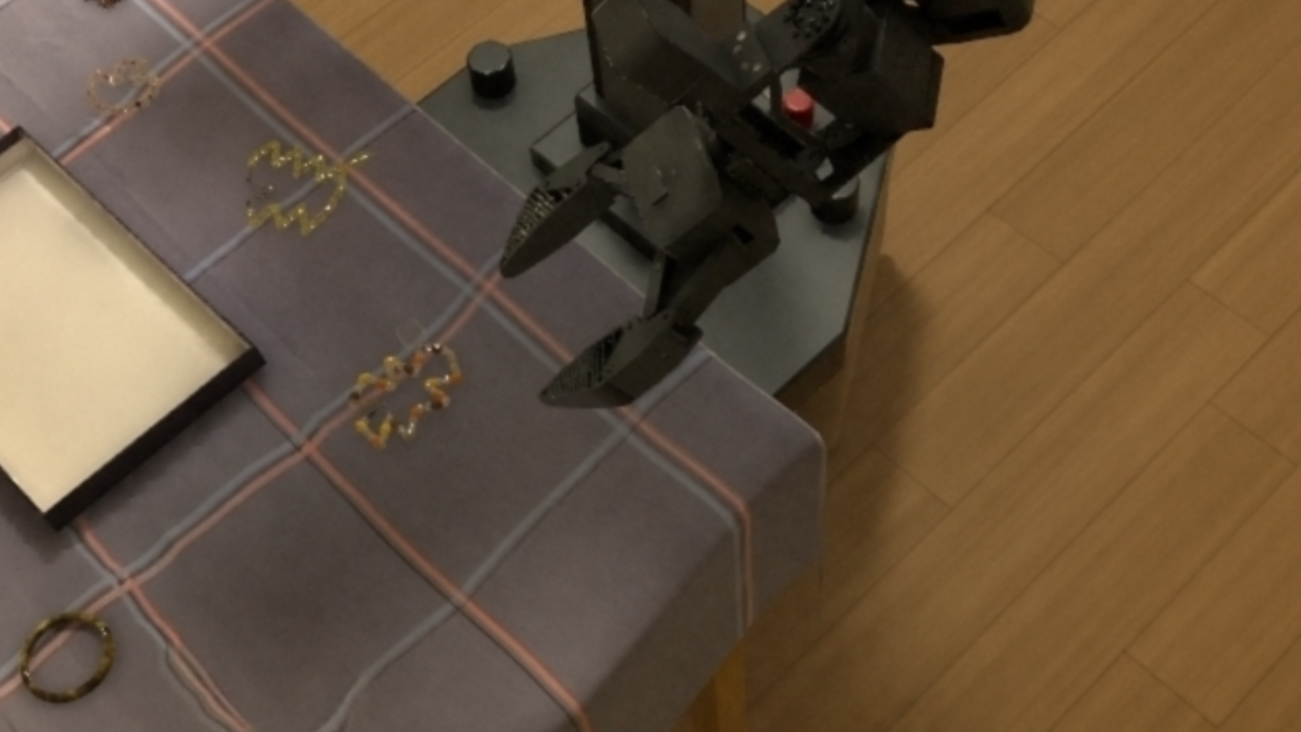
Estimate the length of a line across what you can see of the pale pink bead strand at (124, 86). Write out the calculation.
Actual size ≈ 5.7 cm
Edge pixels: (91, 103), (154, 72)
Size in pixels = √((154 − 91)² + (103 − 72)²) = 70 px
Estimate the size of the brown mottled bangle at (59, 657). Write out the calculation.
Actual size ≈ 6.4 cm
Edge pixels: (21, 657), (113, 657)
Size in pixels = 113 − 21 = 92 px
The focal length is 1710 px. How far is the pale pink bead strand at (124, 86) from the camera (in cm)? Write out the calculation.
Distance = focal length × actual size ÷ size in pixels = 1710 × 5.7 ÷ 70 = 139.2 cm
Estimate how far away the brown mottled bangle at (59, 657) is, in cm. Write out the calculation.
Distance = focal length × actual size ÷ size in pixels = 1710 × 6.4 ÷ 92 = 119.0 cm
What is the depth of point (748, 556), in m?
1.24
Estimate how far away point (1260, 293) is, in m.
2.11
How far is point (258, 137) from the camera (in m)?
1.39
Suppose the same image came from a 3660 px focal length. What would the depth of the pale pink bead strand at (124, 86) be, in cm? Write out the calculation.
Distance = focal length × actual size ÷ size in pixels = 3660 × 5.7 ÷ 70 = 298.0 cm
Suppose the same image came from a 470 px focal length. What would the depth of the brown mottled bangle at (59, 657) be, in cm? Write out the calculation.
Distance = focal length × actual size ÷ size in pixels = 470 × 6.4 ÷ 92 = 32.7 cm
